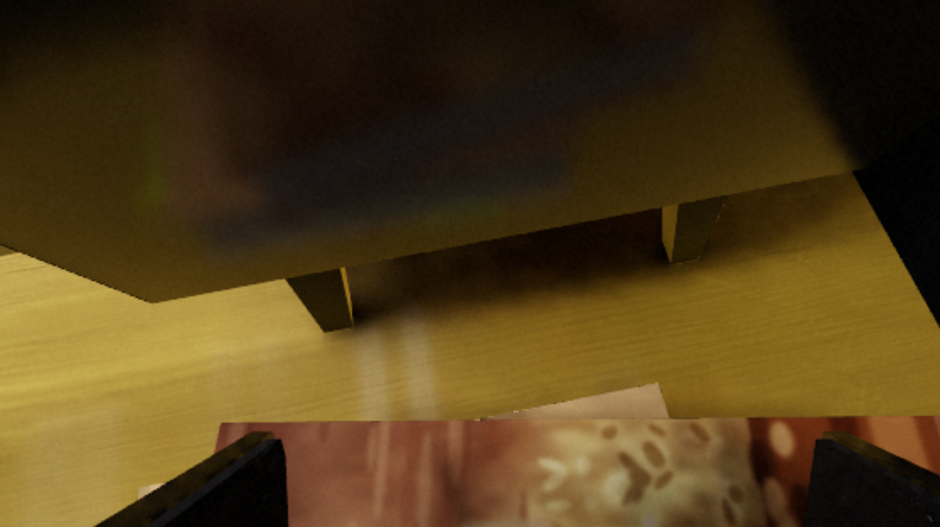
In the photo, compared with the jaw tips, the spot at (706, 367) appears higher.
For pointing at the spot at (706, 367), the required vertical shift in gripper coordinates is down.
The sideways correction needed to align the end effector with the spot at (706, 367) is 0.130 m to the right.
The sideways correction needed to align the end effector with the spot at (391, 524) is 0.046 m to the left.
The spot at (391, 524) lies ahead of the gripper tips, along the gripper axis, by 0.057 m.
